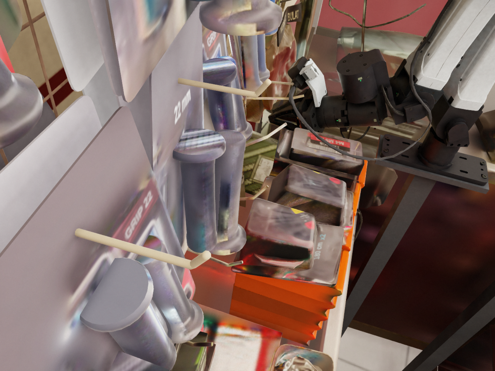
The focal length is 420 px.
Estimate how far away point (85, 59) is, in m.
0.22
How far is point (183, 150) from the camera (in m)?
0.33
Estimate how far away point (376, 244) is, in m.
1.02
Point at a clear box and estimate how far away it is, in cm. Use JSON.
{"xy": [271, 230], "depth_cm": 56.1}
